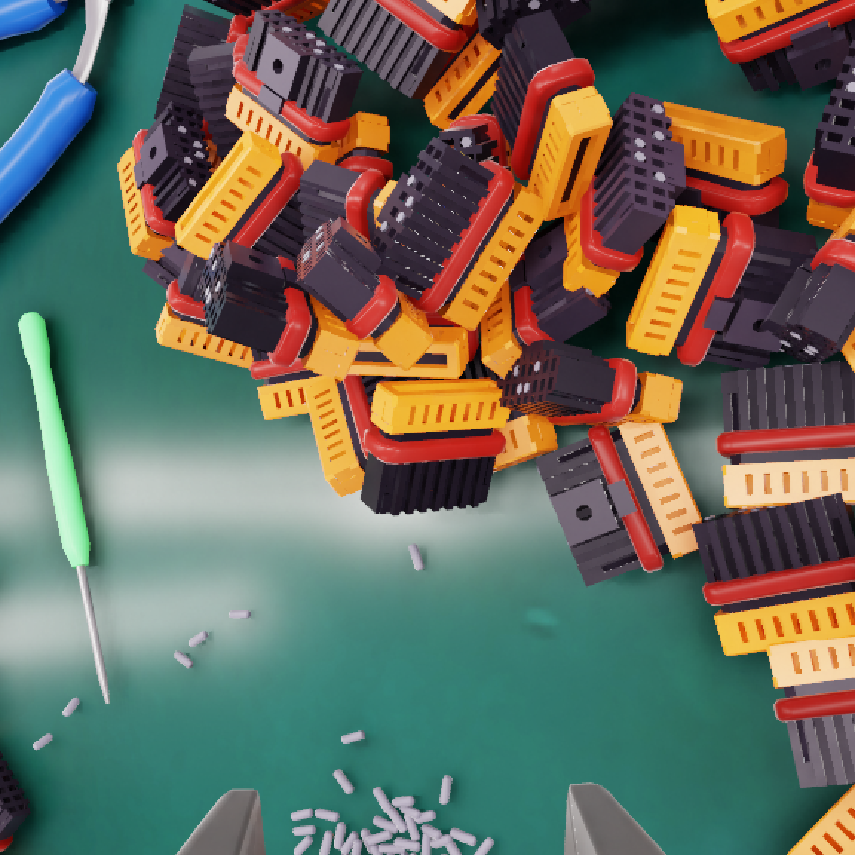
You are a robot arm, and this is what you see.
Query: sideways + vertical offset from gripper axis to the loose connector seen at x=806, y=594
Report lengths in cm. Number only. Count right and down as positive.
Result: [8.9, 5.7]
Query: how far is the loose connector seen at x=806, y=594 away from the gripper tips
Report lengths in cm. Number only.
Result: 16.5
